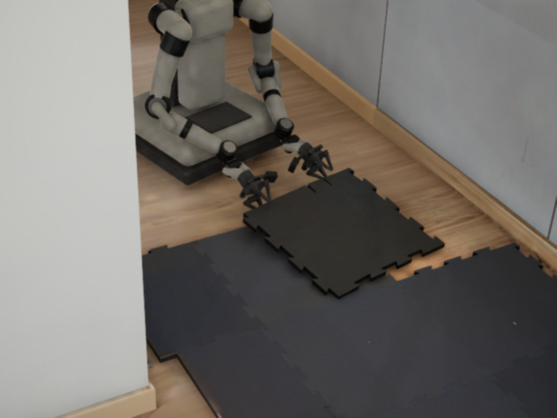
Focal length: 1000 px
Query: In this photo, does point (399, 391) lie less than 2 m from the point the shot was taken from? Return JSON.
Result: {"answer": false}
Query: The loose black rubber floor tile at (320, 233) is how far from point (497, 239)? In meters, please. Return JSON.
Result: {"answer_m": 0.62}
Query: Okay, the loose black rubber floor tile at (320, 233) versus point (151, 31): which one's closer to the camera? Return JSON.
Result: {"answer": "loose black rubber floor tile at (320, 233)"}
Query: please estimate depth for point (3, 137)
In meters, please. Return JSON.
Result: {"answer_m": 2.08}
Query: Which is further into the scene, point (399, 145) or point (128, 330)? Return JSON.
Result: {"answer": "point (399, 145)"}
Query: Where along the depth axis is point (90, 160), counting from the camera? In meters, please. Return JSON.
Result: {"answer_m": 2.21}
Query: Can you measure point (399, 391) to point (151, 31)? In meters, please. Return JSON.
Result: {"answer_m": 2.58}
